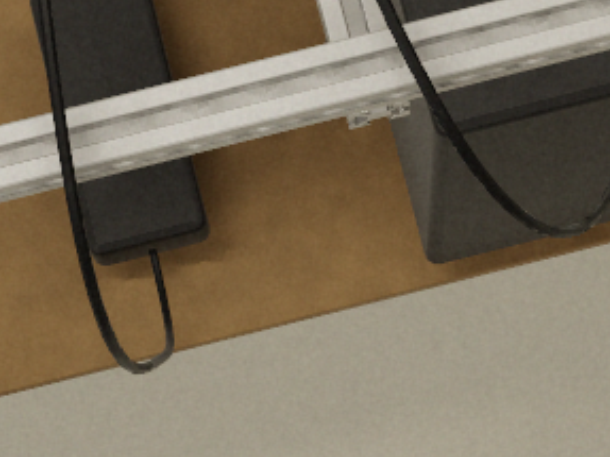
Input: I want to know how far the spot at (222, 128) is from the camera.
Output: 2.9 feet
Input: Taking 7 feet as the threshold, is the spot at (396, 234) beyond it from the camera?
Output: no
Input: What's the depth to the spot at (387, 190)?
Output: 4.7 feet
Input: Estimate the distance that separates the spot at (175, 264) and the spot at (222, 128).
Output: 1.8 feet
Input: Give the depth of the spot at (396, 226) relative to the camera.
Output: 4.6 feet
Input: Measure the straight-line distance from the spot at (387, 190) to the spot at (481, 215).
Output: 0.4 feet
